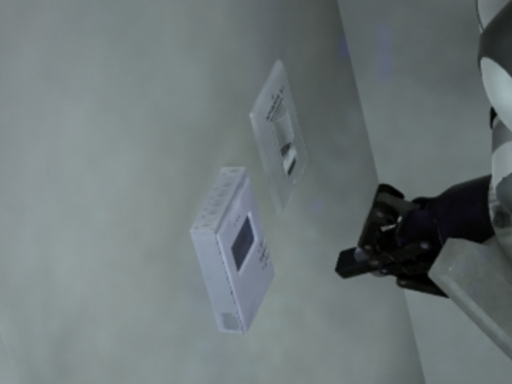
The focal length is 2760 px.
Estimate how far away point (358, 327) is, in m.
2.65
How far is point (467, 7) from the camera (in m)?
2.49
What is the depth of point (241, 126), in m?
2.35
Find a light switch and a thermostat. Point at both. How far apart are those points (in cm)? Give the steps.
Light switch: pixel (278, 109), depth ≈ 240.7 cm
Thermostat: pixel (238, 270), depth ≈ 230.8 cm
Offset across the image ≈ 14.6 cm
Depth offset = 240.7 - 230.8 = 9.9 cm
Straight-line distance = √(offset across the image² + depth offset²) = √(14.6² + 9.9²) = 17.6 cm
